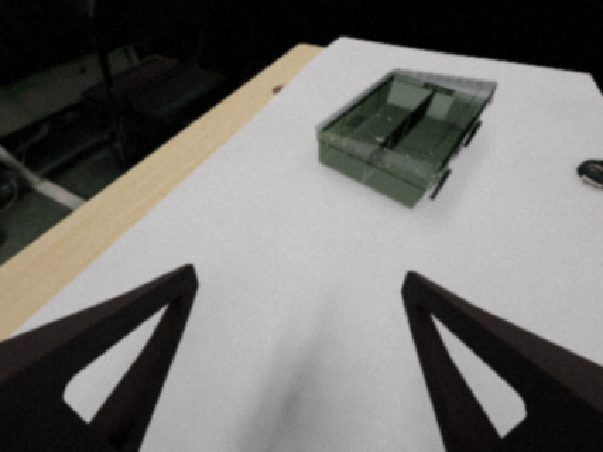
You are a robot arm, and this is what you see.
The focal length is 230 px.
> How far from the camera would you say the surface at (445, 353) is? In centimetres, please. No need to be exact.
Roughly 9 cm.
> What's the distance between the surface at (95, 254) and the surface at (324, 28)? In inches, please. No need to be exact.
Roughly 57 in.
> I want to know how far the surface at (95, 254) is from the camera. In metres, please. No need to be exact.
Roughly 0.24 m.
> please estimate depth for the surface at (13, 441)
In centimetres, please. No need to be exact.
Roughly 5 cm.
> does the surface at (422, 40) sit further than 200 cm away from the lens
No.
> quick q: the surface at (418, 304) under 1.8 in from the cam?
No.
